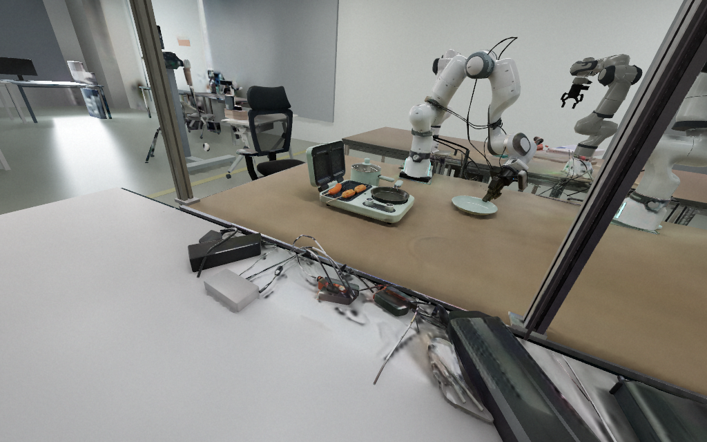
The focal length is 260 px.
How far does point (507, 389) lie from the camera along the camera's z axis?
17.40 inches

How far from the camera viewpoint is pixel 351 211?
1.05 meters

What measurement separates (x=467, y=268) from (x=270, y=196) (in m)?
0.84

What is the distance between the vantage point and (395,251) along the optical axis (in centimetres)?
85.4

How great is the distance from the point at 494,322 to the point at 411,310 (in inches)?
6.97

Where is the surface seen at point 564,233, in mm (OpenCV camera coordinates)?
(859, 52, 1069)

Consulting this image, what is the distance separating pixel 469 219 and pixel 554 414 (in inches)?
31.13

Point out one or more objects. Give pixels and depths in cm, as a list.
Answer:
- black frying pan (387,193): 118.2 cm
- office chair (270,165): 247.9 cm
- big adapter (197,254): 70.1 cm
- light green plate (473,205): 124.6 cm
- plastic bag (437,353): 53.1 cm
- light grey box (226,286): 62.5 cm

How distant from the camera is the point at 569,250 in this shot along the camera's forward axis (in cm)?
49.4

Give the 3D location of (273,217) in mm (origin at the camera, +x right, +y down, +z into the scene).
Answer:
(-302, -14, 994)

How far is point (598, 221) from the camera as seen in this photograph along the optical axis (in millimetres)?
460

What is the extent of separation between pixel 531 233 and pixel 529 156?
0.43 m

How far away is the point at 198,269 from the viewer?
27.69 inches

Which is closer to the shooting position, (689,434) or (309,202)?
(689,434)

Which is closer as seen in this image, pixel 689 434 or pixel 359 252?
pixel 689 434

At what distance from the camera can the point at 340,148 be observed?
1.21 meters

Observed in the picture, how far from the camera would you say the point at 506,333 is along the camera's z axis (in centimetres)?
54.7

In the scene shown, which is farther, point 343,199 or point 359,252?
point 343,199
